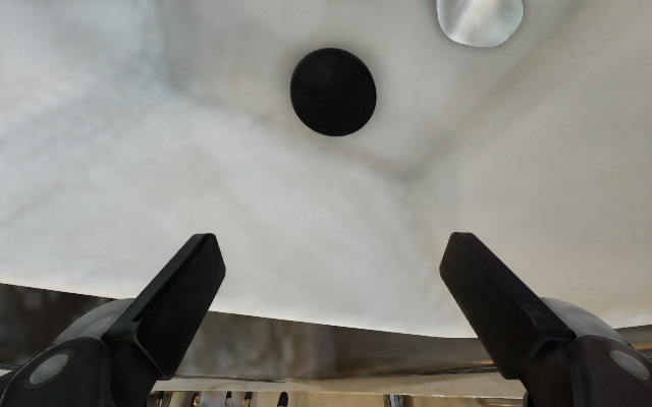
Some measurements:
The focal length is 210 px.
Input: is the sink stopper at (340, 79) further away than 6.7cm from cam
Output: yes
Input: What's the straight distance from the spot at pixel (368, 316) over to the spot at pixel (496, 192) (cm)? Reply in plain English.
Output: 14.8cm or so.
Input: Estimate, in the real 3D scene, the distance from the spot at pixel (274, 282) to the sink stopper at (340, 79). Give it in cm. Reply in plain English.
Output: Around 15.6cm, point to point.
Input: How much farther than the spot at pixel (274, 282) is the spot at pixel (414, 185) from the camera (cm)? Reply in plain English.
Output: Around 11.2cm, I think.
